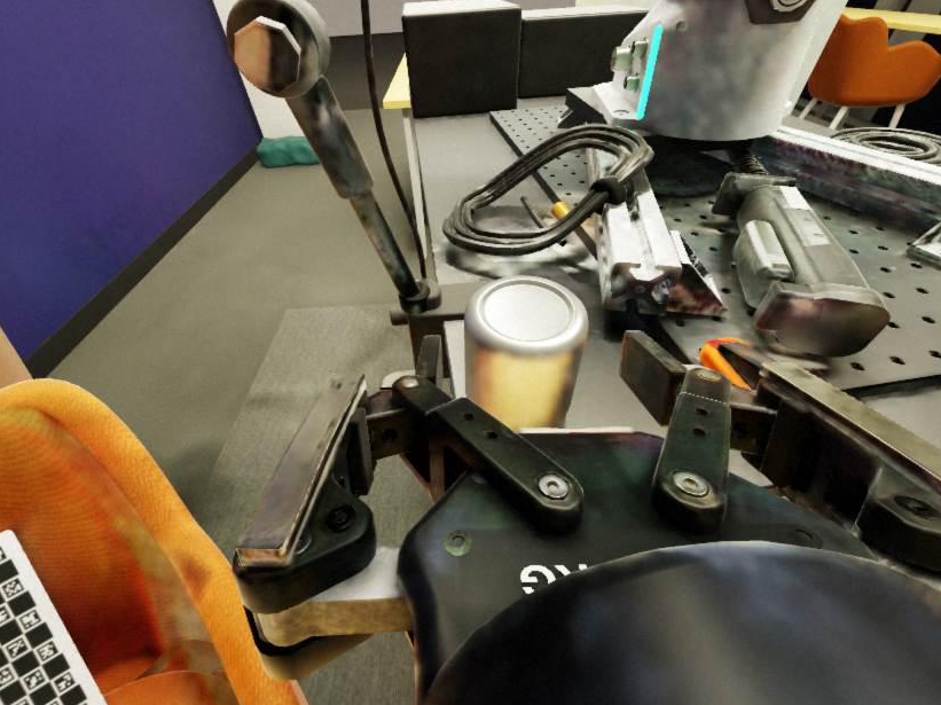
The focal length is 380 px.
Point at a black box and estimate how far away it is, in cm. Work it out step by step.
Location: (476, 42)
Edge pixels: (406, 61), (518, 53)
Size in pixels = √((518 − 406)² + (61 − 53)²) = 112 px
Actual size ≈ 18.6 cm
Depth = focal length × actual size / size in pixels = 380 × 18.6 / 112 = 63.1 cm
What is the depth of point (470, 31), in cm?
59.9
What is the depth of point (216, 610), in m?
0.33
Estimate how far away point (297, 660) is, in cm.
6.8
